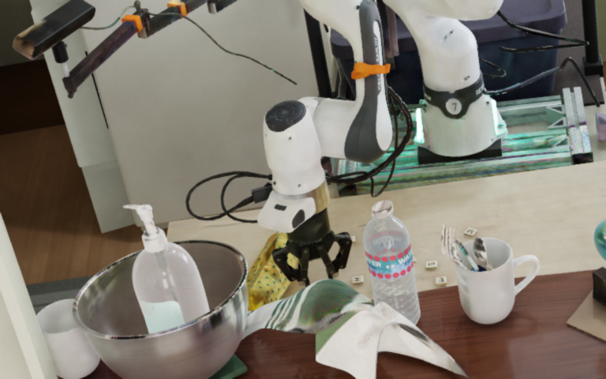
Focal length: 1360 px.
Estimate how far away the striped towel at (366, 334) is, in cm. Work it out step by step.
Physical size: about 29.7 cm
Edge pixels: (268, 303), (459, 365)
Size in the image = sqrt((459 - 268)^2 + (365 - 303)^2) = 201 px
Depth = focal length * physical size / size in the image = 1360 * 29.7 / 201 = 201.0 cm
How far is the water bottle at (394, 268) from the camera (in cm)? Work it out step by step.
Physical size: about 6.3 cm
Edge pixels: (369, 273), (413, 265)
Size in the image = sqrt((413 - 369)^2 + (273 - 265)^2) = 45 px
Depth = focal length * physical size / size in the image = 1360 * 6.3 / 45 = 190.4 cm
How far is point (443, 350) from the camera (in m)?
1.870
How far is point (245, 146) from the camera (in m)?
4.127
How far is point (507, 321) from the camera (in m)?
1.960
